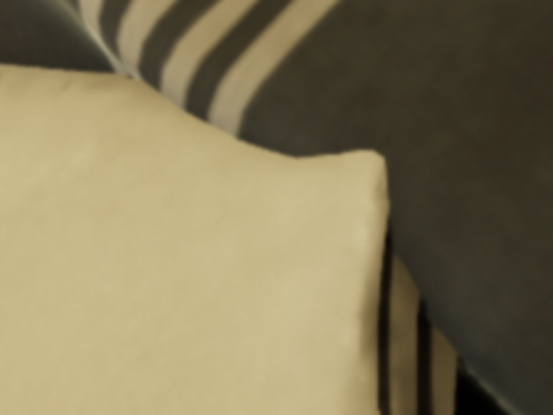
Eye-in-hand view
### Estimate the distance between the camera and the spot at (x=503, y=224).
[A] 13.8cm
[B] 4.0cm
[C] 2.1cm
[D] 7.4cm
[A]

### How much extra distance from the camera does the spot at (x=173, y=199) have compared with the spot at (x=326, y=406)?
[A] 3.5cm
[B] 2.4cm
[B]

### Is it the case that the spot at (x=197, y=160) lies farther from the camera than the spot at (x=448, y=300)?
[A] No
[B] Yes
[B]

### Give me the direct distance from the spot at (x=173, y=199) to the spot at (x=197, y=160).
0.6cm

